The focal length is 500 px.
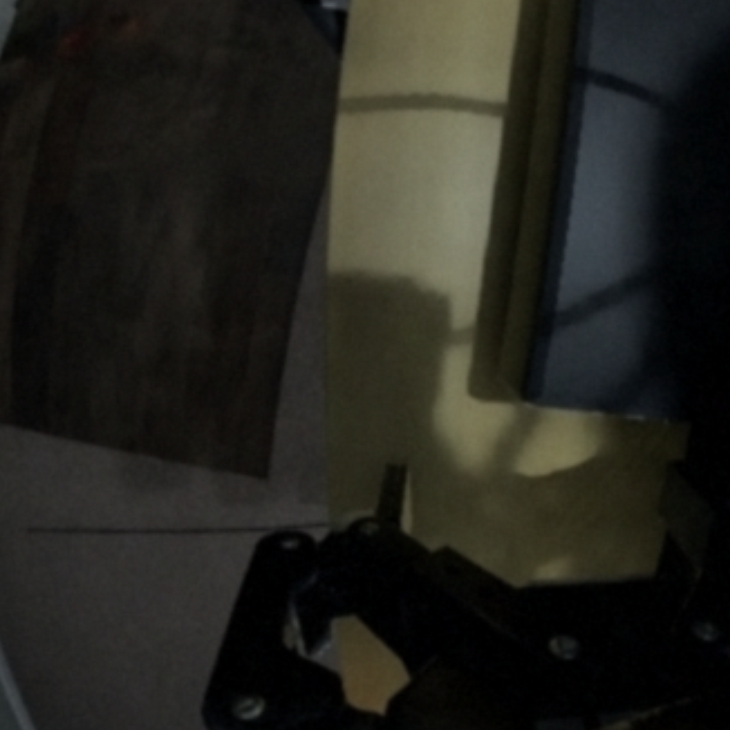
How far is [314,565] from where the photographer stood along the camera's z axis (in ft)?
0.334

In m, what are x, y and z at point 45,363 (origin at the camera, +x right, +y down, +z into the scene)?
(-0.933, -0.042, 1.264)

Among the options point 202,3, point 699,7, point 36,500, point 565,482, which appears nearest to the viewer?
point 699,7

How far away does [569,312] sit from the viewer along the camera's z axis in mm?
127

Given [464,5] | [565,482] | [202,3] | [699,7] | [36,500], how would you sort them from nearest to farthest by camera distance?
[699,7], [464,5], [565,482], [202,3], [36,500]

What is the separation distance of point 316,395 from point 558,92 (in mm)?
1178

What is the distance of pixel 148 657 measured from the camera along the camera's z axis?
4.795 ft

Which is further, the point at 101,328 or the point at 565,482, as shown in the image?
the point at 101,328

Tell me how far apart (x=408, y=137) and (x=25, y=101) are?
62.31 inches

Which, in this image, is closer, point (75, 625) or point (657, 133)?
point (657, 133)

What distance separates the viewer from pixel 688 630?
0.200 feet

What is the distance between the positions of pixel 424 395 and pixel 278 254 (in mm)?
1112

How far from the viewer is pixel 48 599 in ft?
4.648

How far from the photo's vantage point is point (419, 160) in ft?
0.501

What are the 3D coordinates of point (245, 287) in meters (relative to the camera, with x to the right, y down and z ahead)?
(-0.303, -0.197, 1.231)

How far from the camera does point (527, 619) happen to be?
7.1 cm

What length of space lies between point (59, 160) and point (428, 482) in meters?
1.465

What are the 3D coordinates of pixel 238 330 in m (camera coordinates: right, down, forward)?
(-0.323, -0.093, 1.252)

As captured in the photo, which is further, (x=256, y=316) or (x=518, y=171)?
(x=256, y=316)

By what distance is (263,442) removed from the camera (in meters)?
1.311

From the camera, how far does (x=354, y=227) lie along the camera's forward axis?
157 millimetres

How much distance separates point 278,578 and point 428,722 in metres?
0.046

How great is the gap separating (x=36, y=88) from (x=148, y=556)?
1437mm
